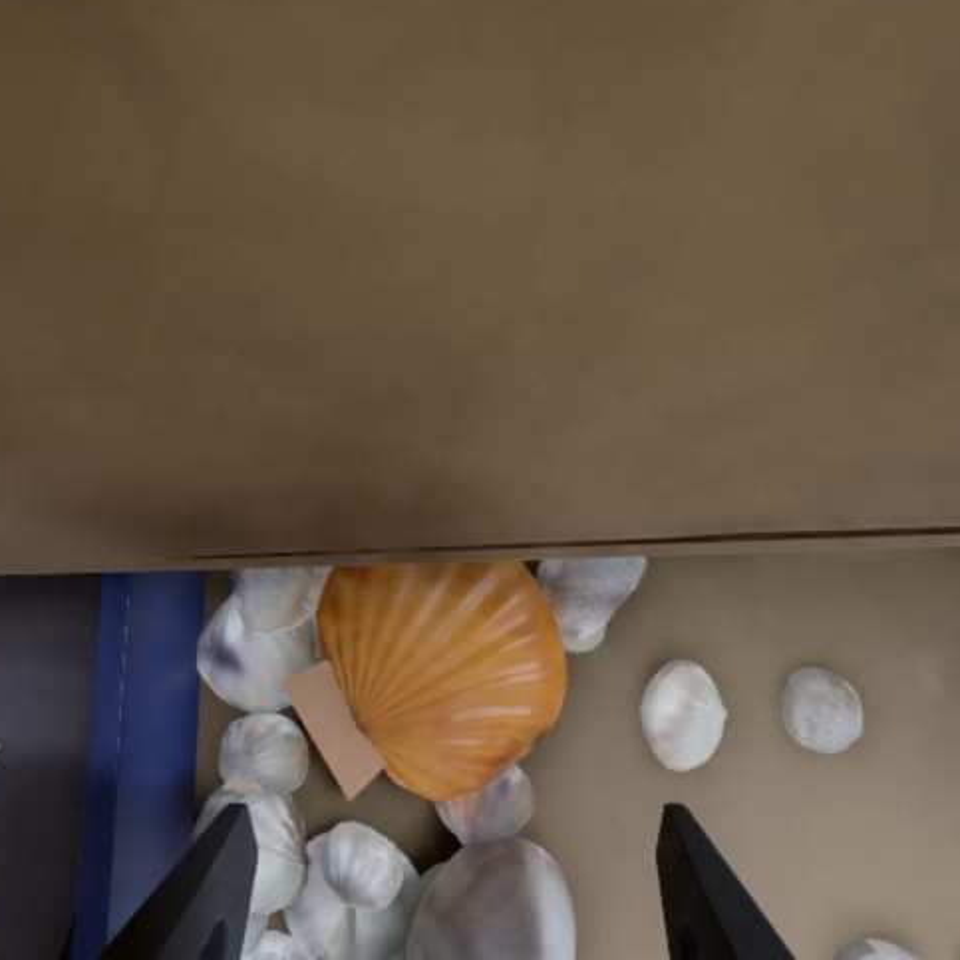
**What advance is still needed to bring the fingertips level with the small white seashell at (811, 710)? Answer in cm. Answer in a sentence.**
The forward distance from the fingertips along the approach axis to the small white seashell at (811, 710) is 4.9 cm.

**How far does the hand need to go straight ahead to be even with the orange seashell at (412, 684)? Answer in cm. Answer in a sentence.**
Ignoring sideways offset, the orange seashell at (412, 684) is ahead of the fingertips along the gripper's pointing direction by 4.3 cm.

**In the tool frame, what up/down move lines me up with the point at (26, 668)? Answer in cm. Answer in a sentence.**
For the arm to point straight at the point at (26, 668), its up/down shift in the tool frame is 2.5 cm down.

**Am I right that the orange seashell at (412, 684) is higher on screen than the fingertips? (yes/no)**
Yes.

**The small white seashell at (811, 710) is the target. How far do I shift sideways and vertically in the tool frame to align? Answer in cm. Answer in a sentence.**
The alignment correction needed for the small white seashell at (811, 710) in the gripper's own frame is 8.4 cm right and 2.9 cm down.

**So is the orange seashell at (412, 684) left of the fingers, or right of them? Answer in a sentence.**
Relative to the gripper, the orange seashell at (412, 684) is on the left.

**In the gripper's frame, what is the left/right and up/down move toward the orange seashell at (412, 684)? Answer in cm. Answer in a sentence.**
The alignment correction needed for the orange seashell at (412, 684) in the gripper's own frame is 1.2 cm left and 1.4 cm down.

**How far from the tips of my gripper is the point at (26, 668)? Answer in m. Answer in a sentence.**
The distance from the fingertips to the point at (26, 668) is 0.128 m.

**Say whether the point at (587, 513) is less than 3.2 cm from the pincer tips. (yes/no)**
no

